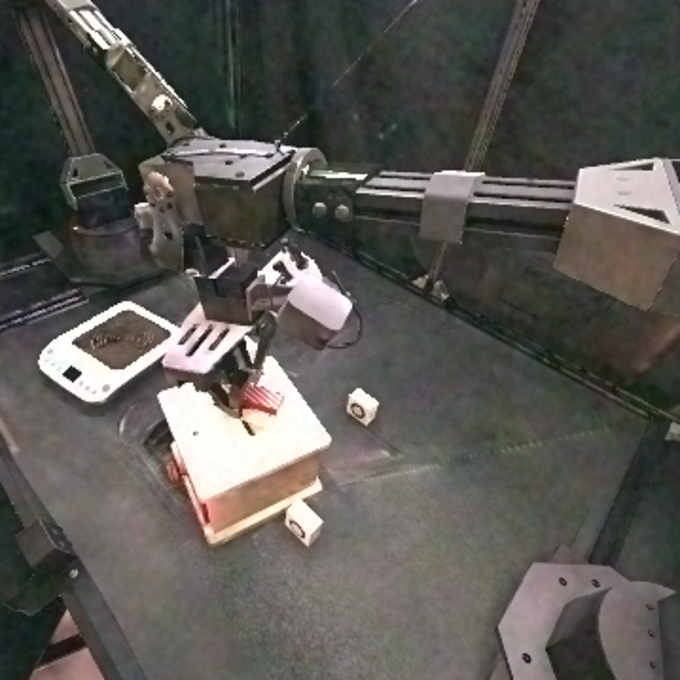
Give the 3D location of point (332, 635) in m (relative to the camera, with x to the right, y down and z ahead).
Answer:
(-0.016, 0.295, 0.392)

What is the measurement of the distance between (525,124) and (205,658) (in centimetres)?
78.1

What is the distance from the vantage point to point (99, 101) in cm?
78.1

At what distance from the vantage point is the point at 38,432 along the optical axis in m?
0.50

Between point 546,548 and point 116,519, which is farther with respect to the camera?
point 546,548

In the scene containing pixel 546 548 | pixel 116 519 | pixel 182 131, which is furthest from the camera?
pixel 546 548

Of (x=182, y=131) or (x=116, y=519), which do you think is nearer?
(x=116, y=519)

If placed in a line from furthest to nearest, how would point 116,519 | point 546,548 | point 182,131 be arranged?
point 546,548 → point 182,131 → point 116,519

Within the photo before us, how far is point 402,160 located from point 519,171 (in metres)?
0.21

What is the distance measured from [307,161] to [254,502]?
358 mm

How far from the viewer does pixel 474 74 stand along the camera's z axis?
66.2 centimetres

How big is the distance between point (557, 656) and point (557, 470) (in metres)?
0.26

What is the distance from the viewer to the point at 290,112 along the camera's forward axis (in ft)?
2.98

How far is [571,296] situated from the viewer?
0.71m

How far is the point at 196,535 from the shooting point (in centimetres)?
43.7

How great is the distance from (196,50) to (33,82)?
0.32 m

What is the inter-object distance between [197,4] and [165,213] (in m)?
0.80

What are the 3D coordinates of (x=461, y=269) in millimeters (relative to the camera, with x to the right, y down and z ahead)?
(210, -128, 813)

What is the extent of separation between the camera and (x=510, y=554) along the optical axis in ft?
1.61

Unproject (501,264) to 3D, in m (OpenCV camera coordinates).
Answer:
(0.263, -0.128, 0.760)

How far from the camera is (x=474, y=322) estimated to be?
818 mm

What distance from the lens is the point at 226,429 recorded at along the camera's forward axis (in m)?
0.42
